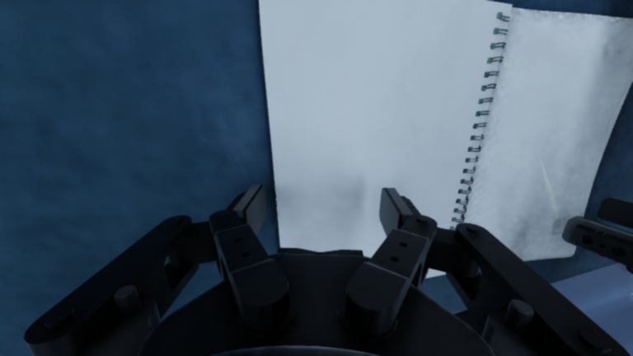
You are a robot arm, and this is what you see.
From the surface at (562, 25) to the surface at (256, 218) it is 9.5 in.
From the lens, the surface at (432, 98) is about 6.3 in away.
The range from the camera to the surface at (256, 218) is 5.4 in.
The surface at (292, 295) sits 2.7 in from the camera.
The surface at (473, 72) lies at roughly 6.3 in from the camera.
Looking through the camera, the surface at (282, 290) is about 2.4 in away.
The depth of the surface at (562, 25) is 6.7 in.
